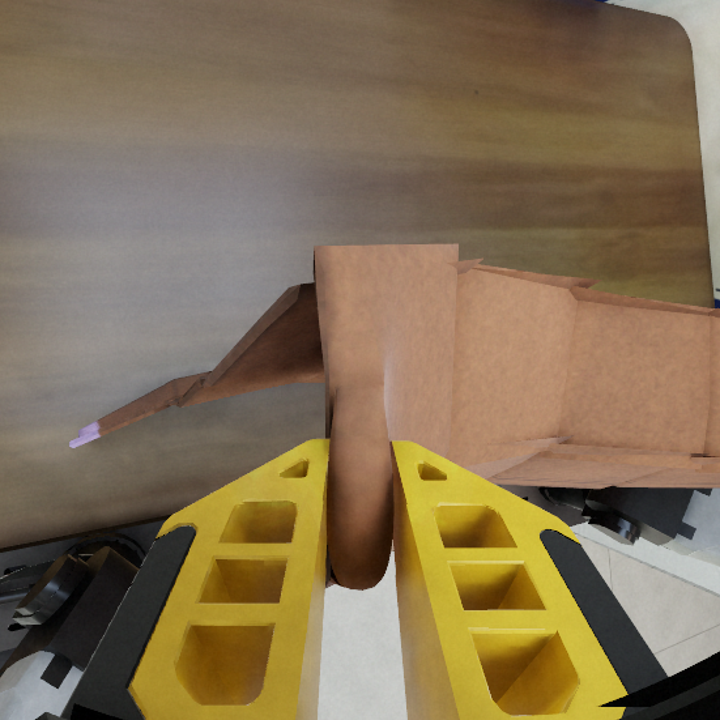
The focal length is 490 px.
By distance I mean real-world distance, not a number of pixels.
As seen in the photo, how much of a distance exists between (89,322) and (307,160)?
239 mm

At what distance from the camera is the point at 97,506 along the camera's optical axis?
0.39 m

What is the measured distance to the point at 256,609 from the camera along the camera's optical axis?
0.07 meters

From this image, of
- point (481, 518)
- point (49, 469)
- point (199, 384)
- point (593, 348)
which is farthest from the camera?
point (49, 469)

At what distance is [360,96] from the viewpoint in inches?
18.46

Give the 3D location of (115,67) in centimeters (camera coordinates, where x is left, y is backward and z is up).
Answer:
(20.2, -38.3, 24.2)

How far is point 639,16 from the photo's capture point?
0.62 meters

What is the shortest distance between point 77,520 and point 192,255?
230 mm

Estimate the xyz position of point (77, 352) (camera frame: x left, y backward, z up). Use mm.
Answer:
(223, -380, 7)

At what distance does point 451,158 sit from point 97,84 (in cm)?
33.8

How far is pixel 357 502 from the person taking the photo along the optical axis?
9.2 centimetres

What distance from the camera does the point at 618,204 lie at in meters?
0.61

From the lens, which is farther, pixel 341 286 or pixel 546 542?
pixel 341 286

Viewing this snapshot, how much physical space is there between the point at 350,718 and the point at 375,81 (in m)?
1.43

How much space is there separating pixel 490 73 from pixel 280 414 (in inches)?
17.08

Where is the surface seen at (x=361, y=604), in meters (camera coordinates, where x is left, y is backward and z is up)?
(-0.001, -1.296, -0.619)

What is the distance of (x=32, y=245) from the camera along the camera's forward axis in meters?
0.36

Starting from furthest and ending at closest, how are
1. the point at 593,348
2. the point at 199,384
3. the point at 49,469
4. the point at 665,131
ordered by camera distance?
the point at 665,131, the point at 49,469, the point at 593,348, the point at 199,384

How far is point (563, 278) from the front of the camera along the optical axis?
213mm

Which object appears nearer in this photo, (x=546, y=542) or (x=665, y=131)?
(x=546, y=542)

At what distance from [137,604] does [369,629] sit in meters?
1.40

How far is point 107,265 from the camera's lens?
386mm
